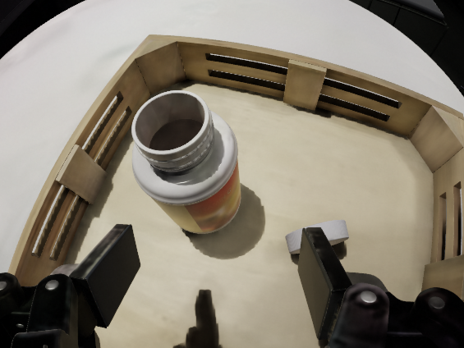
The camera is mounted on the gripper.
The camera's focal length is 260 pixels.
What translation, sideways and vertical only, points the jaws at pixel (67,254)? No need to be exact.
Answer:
13 cm to the left, 5 cm down
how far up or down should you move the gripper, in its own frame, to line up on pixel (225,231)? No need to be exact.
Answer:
3 cm down
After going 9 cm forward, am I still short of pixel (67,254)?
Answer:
no
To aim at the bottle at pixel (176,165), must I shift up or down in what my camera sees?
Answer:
up
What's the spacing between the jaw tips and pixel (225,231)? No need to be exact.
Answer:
8 cm
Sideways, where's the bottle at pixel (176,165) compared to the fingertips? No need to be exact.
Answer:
2 cm to the left
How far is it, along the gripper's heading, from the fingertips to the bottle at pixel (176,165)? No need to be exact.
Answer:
1 cm
